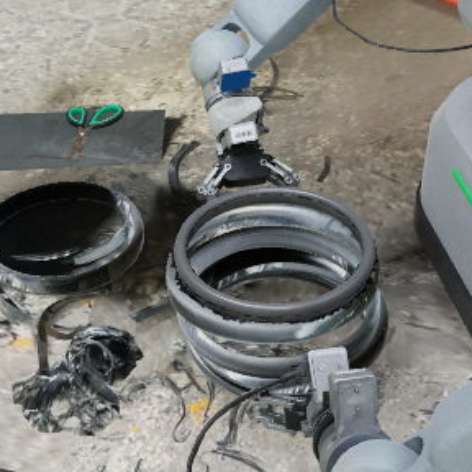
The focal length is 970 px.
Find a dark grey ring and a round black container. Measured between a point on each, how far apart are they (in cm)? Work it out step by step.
Dark grey ring: at (235, 310), depth ~ 114.6 cm
Round black container: at (118, 269), depth ~ 146.9 cm
Difference across the image ~ 14.6 cm
Depth difference = 146.9 - 114.6 = 32.3 cm
Total distance = sqrt(difference across the image**2 + depth difference**2) = sqrt(14.6**2 + 32.3**2) = 35.4 cm
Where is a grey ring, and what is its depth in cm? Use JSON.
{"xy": [338, 249], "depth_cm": 129.4}
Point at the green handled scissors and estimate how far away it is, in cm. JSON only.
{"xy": [81, 125], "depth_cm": 180.3}
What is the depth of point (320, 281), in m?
1.422
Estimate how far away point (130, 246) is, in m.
1.485
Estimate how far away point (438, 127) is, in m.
1.316
